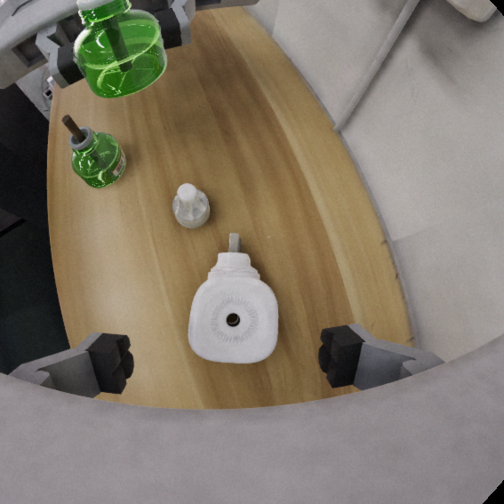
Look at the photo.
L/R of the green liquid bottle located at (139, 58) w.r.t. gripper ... left
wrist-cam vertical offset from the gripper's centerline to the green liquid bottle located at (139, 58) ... up 12 centimeters
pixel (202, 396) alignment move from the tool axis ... left 2 centimeters and down 9 centimeters
